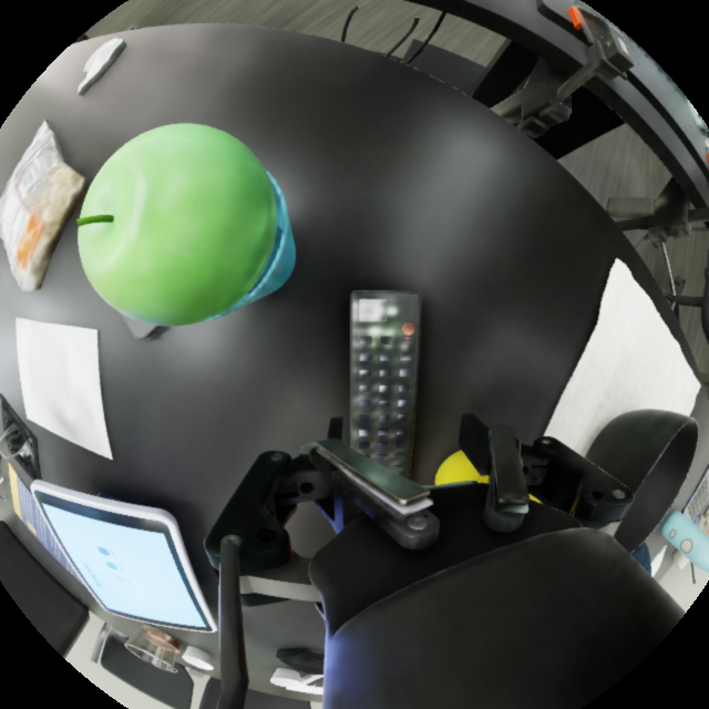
Q: The white paper located at (62, 360) and the plastic bag located at (71, 198): which one is nearer to the camera?
A: The plastic bag.
Q: The green sphere located at (195, 214) and the tablet located at (156, 568): which one is nearer to the camera?
A: The green sphere.
Q: Pixel (226, 127) and pixel (180, 564): which one is nearer to the camera?
A: Pixel (226, 127).
